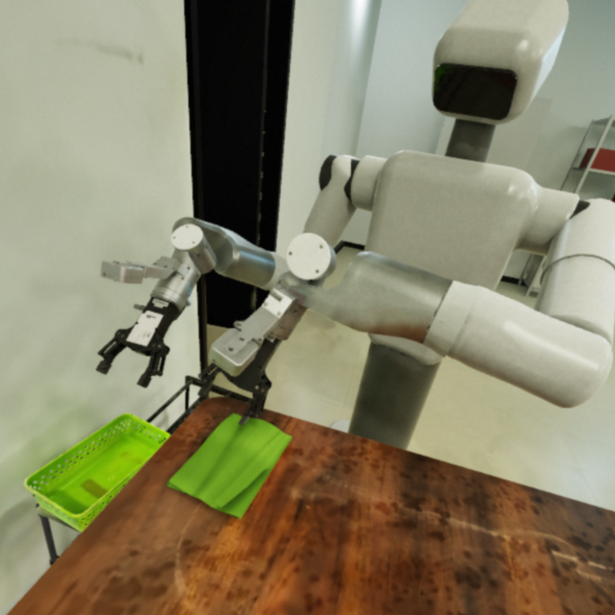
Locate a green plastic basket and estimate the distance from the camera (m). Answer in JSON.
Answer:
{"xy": [85, 485], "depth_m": 0.809}

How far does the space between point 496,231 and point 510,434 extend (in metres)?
1.635

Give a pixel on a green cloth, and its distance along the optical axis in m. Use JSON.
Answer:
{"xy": [215, 471], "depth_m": 0.503}

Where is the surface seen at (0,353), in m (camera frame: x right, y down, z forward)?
(-0.604, 0.098, 0.705)

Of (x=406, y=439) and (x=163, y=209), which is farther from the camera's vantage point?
(x=163, y=209)

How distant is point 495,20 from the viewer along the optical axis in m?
0.469

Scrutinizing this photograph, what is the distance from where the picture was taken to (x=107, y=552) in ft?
1.307

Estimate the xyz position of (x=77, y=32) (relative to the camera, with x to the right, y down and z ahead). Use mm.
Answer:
(-446, -530, 758)

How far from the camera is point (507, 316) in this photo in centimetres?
34.7

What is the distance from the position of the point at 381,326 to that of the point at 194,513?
36.3cm

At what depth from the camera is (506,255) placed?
552 millimetres

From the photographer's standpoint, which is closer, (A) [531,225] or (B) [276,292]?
(B) [276,292]

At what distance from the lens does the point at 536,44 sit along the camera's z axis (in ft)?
1.455

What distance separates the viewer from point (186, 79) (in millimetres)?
1095

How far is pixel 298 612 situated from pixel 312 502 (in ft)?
0.457

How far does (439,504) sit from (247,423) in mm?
349

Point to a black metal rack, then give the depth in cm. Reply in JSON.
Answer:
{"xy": [188, 382], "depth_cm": 121.2}

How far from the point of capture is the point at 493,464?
1.500 metres

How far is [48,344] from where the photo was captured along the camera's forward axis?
0.801m

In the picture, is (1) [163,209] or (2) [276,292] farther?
(1) [163,209]
